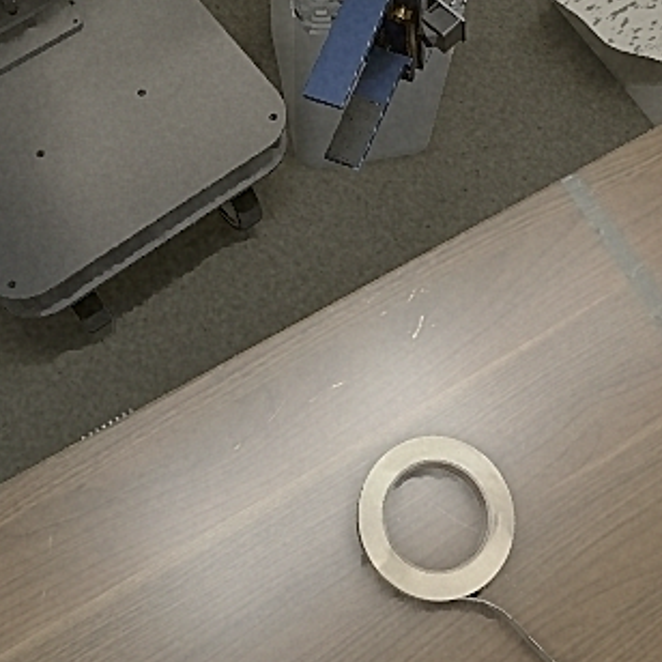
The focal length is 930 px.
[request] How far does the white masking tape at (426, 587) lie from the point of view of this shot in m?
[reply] 0.691 meters
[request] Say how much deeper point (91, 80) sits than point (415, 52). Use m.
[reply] 0.749 meters
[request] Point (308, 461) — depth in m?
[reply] 0.739 meters
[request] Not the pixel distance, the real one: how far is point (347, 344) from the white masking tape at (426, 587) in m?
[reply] 0.196 meters
